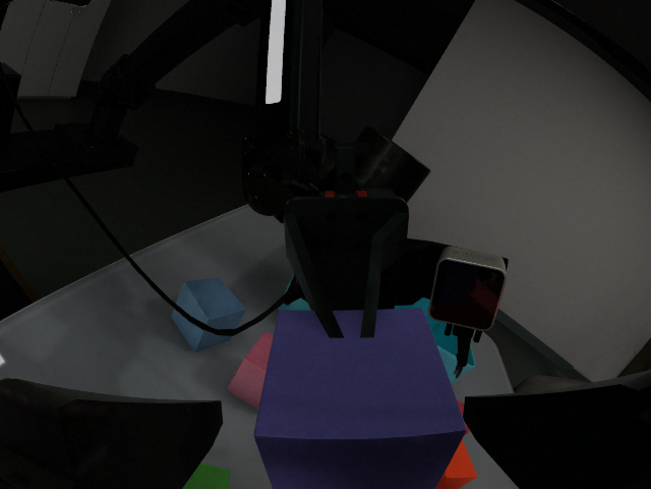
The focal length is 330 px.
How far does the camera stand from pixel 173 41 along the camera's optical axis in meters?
0.332

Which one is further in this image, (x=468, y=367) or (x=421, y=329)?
(x=468, y=367)

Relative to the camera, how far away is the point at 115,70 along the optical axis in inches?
15.26

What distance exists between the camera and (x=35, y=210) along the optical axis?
126.8 centimetres

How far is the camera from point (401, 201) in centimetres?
15.5

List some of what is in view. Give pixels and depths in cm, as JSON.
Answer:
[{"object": "purple block", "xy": [404, 391], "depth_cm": 9.1}]

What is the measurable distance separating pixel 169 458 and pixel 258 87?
0.291 m

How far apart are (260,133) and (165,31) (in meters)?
0.239

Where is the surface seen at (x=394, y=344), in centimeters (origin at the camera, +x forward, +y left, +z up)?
(11.0, -2.4, -3.5)

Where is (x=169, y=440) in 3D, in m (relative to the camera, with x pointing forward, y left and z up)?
(0.076, 0.045, -0.056)

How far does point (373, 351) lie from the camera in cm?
10.7

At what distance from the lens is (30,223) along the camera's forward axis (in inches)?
46.57

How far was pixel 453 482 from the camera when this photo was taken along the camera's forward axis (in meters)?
0.298

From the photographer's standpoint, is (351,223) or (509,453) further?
(351,223)

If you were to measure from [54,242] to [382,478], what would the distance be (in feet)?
5.680

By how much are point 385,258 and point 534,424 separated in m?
0.098

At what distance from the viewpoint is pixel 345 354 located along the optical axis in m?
0.107

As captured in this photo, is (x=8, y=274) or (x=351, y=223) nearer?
(x=351, y=223)
